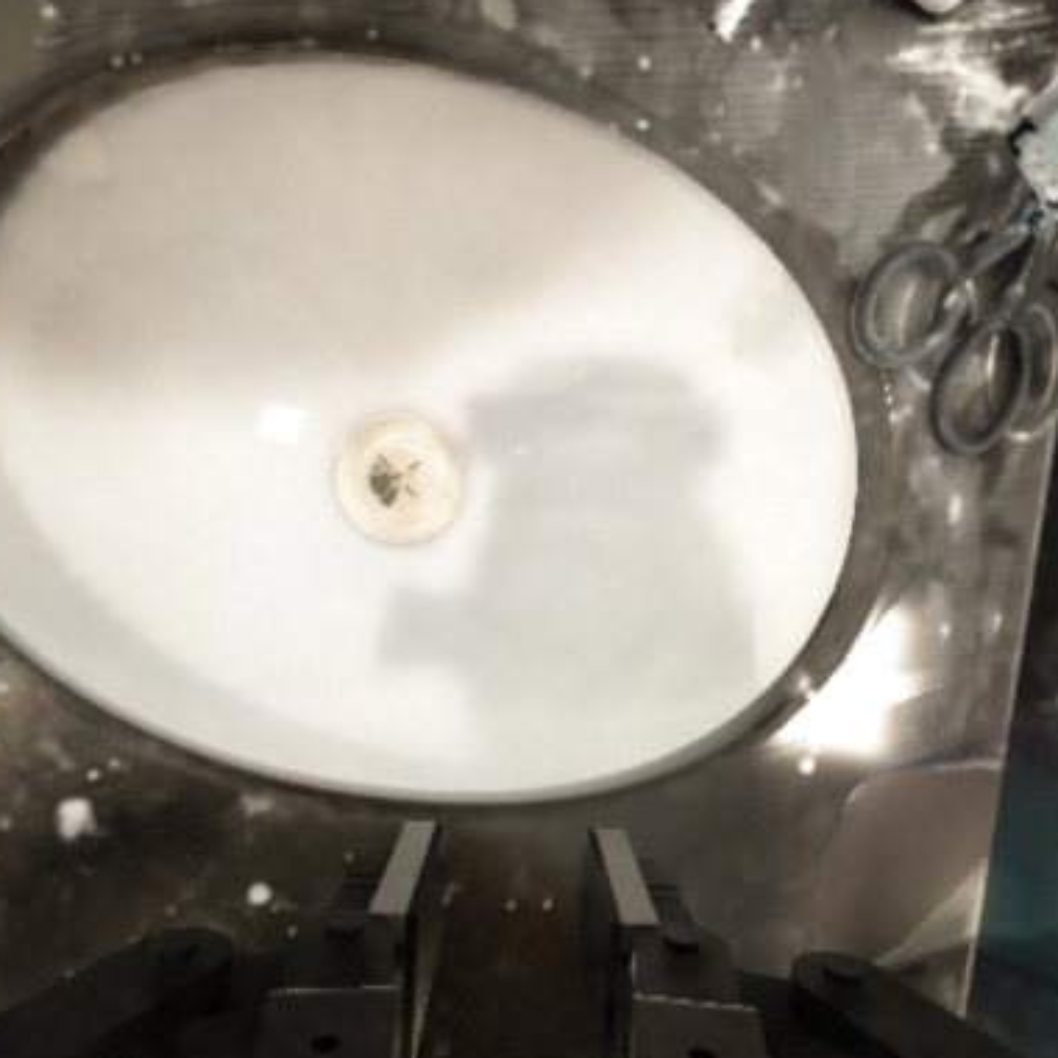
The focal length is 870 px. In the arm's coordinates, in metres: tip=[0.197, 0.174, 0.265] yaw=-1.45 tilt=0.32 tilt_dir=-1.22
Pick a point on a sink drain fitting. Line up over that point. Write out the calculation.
Sink drain fitting: at (419, 510)
Going straight down, the gripper lands at: (353, 703)
Gap right in the picture ≈ 0.033 m
Gap up in the picture ≈ 0.079 m
Picture right, in the arm's axes = (cos(yaw), sin(yaw)) = (cos(-1.45), sin(-1.45)) = (0.121, -0.993)
Picture up, in the arm's axes = (-sin(yaw), cos(yaw)) = (0.993, 0.121)
Move = gap right × picture right + gap up × picture up = 0.033 × (0.121, -0.993) + 0.079 × (0.993, 0.121) = (0.082, -0.023) m
Goal = tip + move = (0.197, 0.174) + (0.082, -0.023) = (0.279, 0.151) m
Distance to move = √(0.082² + (-0.023)²) = 0.085 m
Lined up to begin with (within 0.02 m)? 0.085 ≥ 0.02, so no
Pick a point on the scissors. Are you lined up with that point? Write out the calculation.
Scissors: at (1023, 240)
Going straight down, the gripper lands at: (353, 703)
Gap right in the picture ≈ 0.234 m
Gap up in the picture ≈ 0.190 m
Picture right, in the arm's axes = (cos(yaw), sin(yaw)) = (cos(-1.45), sin(-1.45)) = (0.121, -0.993)
Picture up, in the arm's axes = (-sin(yaw), cos(yaw)) = (0.993, 0.121)
Move = gap right × picture right + gap up × picture up = 0.234 × (0.121, -0.993) + 0.190 × (0.993, 0.121) = (0.217, -0.209) m
Goal = tip + move = (0.197, 0.174) + (0.217, -0.209) = (0.414, -0.035) m
Distance to move = √(0.217² + (-0.209)²) = 0.301 m
Lined up (within 0.02 m)? 0.301 ≥ 0.02, so no
